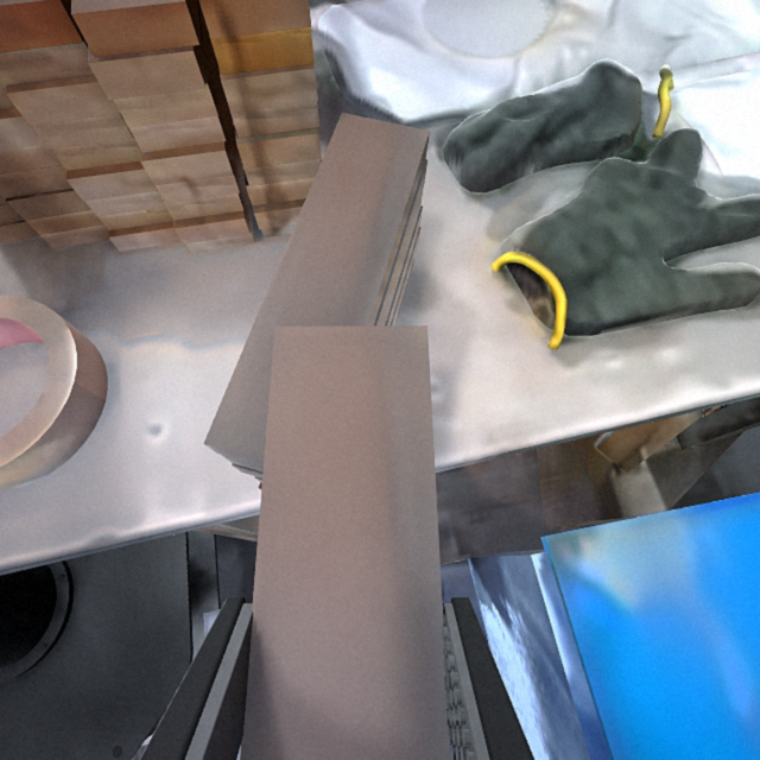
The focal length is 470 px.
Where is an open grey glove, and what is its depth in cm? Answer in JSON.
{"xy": [589, 258], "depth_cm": 31.1}
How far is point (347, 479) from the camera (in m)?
0.122
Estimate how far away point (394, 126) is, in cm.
23.1
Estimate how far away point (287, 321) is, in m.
0.192
